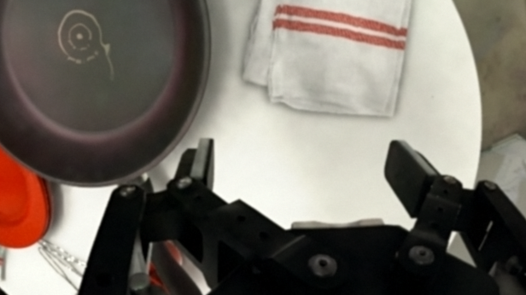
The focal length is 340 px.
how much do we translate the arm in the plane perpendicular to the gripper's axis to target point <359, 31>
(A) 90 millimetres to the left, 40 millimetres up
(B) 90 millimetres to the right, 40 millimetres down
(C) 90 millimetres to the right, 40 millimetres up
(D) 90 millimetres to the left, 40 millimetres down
C
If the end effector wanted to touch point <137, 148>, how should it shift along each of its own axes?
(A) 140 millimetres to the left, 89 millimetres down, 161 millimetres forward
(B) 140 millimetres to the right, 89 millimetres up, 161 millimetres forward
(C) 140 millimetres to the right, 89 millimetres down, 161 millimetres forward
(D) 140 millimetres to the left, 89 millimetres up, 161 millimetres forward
A
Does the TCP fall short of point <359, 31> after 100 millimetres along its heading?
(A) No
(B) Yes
B
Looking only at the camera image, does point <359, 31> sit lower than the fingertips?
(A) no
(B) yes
A
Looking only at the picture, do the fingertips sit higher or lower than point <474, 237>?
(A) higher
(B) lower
A
